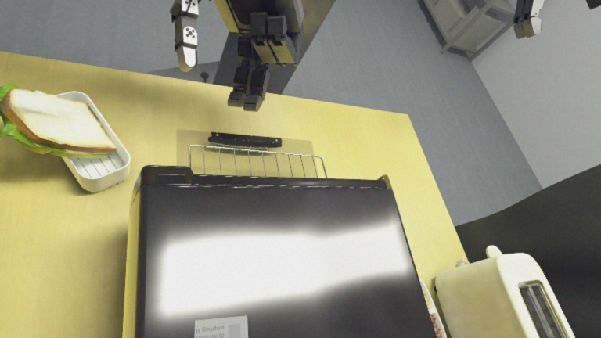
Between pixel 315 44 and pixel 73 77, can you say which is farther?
pixel 315 44

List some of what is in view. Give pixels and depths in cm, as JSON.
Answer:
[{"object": "white rectangular dish", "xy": [90, 180], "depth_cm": 47.8}]

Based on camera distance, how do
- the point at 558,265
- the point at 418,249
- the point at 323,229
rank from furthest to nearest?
the point at 558,265 → the point at 418,249 → the point at 323,229

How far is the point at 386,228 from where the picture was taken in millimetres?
459

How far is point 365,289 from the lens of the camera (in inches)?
15.77

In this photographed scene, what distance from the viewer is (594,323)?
0.708 meters

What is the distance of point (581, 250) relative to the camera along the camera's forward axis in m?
0.793

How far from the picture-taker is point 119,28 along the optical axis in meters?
1.625

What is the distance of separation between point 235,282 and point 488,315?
0.492 meters

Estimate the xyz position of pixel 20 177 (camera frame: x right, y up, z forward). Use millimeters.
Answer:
(-407, -13, 481)

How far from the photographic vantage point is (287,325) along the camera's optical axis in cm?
34.0

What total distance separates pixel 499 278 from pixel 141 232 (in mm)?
577

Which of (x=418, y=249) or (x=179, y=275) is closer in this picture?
(x=179, y=275)

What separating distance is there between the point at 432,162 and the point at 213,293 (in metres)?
2.106

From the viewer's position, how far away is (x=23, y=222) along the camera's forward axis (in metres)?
0.457

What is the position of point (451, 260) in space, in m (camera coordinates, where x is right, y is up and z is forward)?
(0.352, -0.213, 0.774)

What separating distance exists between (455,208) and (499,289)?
1.617m

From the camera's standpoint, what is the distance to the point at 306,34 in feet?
2.450
